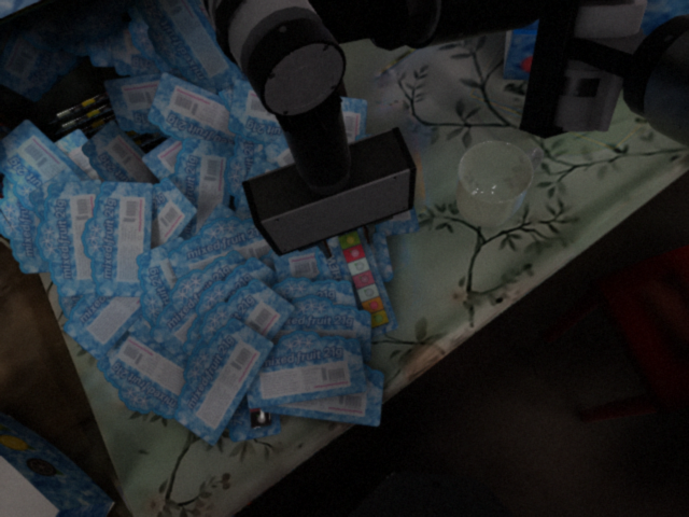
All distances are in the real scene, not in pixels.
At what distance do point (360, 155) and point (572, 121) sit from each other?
228 millimetres

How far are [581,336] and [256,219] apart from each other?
1165mm

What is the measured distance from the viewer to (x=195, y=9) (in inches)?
21.43

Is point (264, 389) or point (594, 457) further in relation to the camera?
point (594, 457)

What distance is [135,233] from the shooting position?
61.0 cm

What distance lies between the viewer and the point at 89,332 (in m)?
0.60

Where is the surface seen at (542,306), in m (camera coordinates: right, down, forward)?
(0.549, 0.133, 1.331)

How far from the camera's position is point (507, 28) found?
37.6 centimetres

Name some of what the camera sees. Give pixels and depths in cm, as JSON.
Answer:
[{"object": "clear mug", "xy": [498, 184], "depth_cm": 64.5}, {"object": "blue packet", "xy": [68, 273], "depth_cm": 60.0}, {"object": "red chair", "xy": [654, 290], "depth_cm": 87.4}]

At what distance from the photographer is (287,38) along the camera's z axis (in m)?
0.25

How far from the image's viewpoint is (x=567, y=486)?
116.2 cm

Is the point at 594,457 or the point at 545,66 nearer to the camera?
the point at 545,66

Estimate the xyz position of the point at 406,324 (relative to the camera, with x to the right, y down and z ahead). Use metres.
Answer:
(0.078, 0.084, 0.608)

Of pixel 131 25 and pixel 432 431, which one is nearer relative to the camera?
pixel 131 25

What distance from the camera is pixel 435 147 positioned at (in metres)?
0.70

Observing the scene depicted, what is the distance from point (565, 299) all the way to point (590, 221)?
778mm

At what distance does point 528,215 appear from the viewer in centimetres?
64.0

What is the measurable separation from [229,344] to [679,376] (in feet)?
2.47
